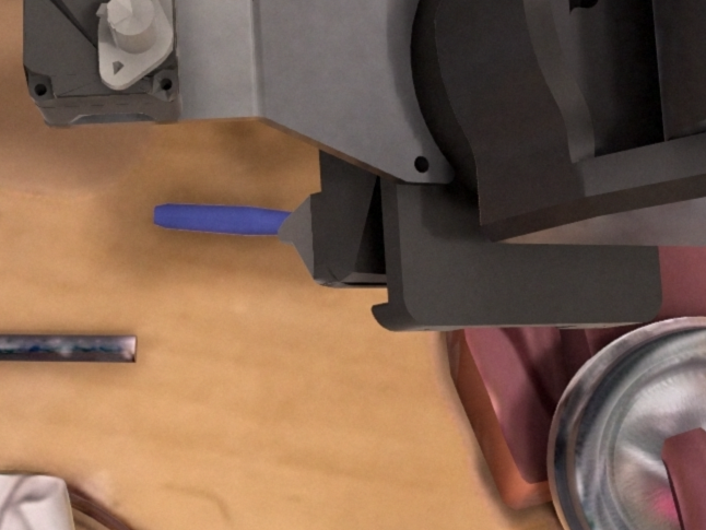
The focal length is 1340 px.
How far is it from the blue seam ripper at (186,218) over to the spot at (79,105) (centimetres)? -> 19.8 centimetres
Could you estimate how far the blue seam ripper at (186,218) is from the camera (centimetres)? -> 42.3 centimetres
What depth does the camera see the spot at (79,105) at (centimetres)? -> 22.5 centimetres
Could you tell me how far apart the spot at (650,336) and the spot at (644,209) really are (centimetres)? -> 18.2 centimetres
Which has more distance from the camera: the spot at (529,331) or the spot at (644,209)? -> the spot at (529,331)
Estimate the distance from the camera to the spot at (650,336). In centimetres, please. -> 38.9 centimetres
